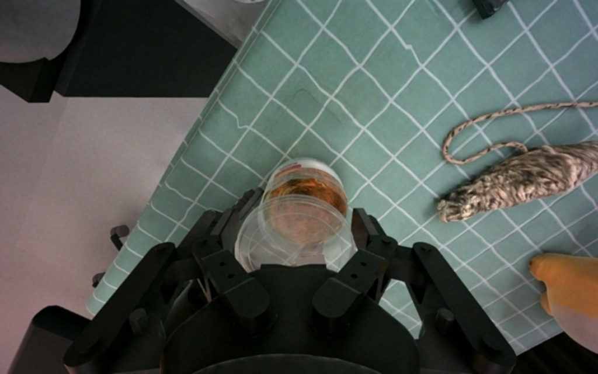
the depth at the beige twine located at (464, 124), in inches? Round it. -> 9 inches
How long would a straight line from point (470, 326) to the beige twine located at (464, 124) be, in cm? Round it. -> 22 centimeters
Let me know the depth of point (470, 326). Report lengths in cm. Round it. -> 7 centimeters
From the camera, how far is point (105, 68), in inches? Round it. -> 10 inches
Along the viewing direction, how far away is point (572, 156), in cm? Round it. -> 20 centimeters
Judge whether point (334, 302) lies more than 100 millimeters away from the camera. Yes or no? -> No
